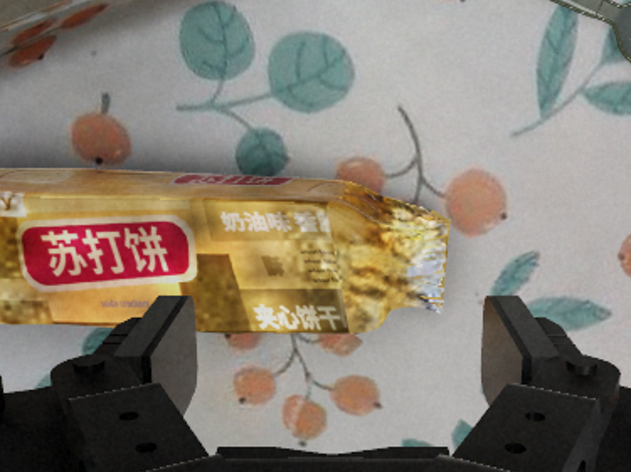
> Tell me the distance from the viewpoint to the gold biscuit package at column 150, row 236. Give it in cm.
30.9cm.
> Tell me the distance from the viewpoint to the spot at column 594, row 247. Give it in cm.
34.7cm.
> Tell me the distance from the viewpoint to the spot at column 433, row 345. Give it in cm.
36.1cm.
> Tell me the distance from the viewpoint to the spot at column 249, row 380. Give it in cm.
36.8cm.
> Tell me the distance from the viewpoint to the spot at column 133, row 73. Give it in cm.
33.4cm.
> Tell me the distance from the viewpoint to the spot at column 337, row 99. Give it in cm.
33.4cm.
